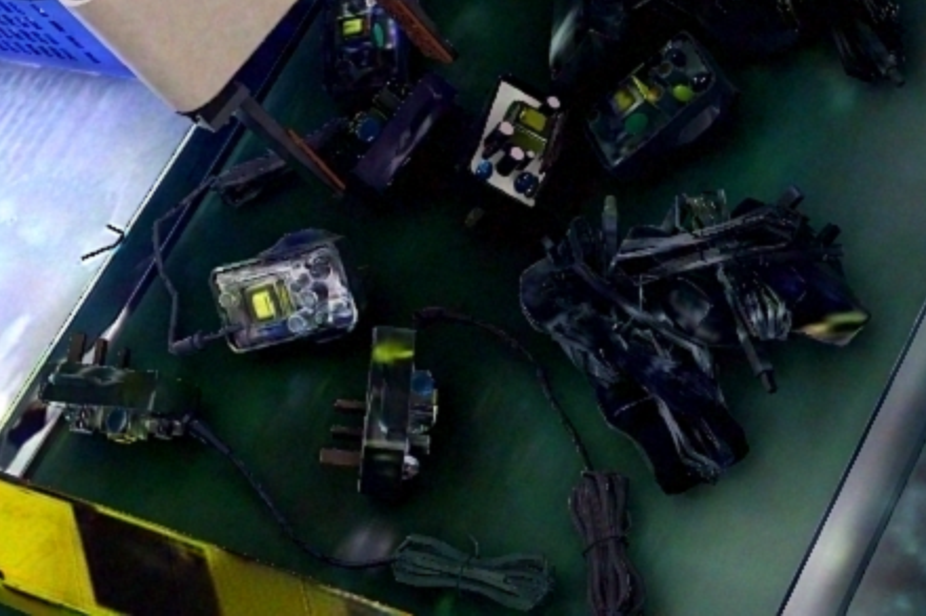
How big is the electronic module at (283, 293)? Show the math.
True size ≈ 7.9 cm
Opposite edges: (219, 312), (370, 269)
Size in pixels = √((370 - 219)² + (312 - 269)²) = 157 px
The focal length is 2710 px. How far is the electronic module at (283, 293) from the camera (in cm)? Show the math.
Distance = focal length · true size / size in pixels = 2710 · 7.9 / 157 = 136.4 cm
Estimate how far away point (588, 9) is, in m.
1.387
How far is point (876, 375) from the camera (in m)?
1.234
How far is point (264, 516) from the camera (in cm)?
131.2
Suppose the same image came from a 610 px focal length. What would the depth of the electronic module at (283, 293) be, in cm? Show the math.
Distance = focal length · true size / size in pixels = 610 · 7.9 / 157 = 30.7 cm
